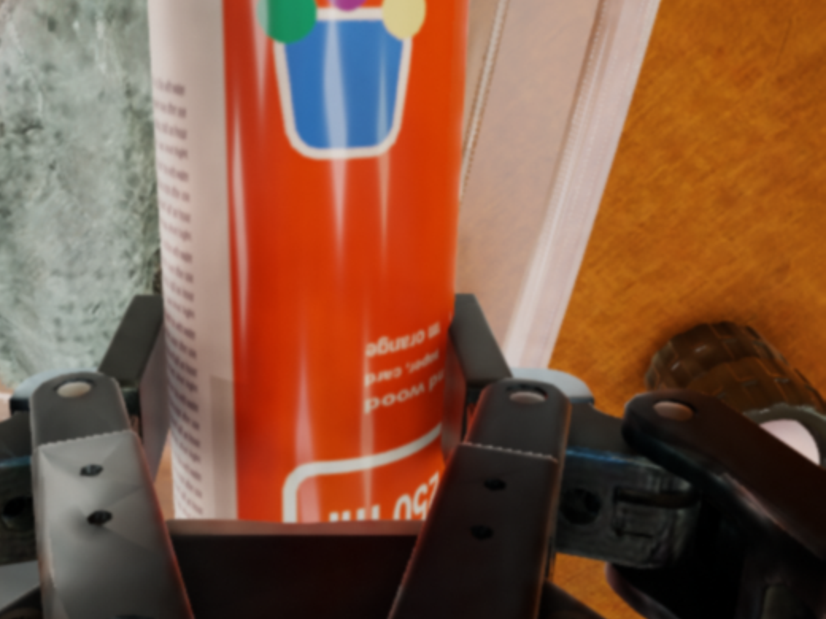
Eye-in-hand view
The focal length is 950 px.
> Please state the horizontal and vertical adjustment that aligns the gripper's axis with the dark hollow cylinder near <704, 351>. Round it.
The horizontal and vertical correction to target the dark hollow cylinder near <704, 351> is 0.16 m to the right and 0.10 m down.
> How far should the end effector advance along its axis to be level with the dark hollow cylinder near <704, 351>? Round it.
Counting only the direction the gripper points, the dark hollow cylinder near <704, 351> is ahead of the jaw tips by 0.21 m.
